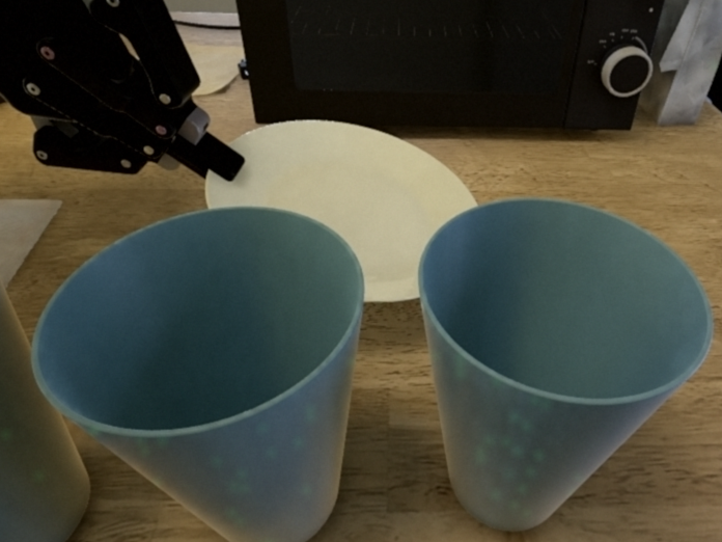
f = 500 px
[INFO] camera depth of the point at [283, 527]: 191 millimeters.
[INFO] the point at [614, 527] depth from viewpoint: 210 millimeters.
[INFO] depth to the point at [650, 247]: 160 millimeters.
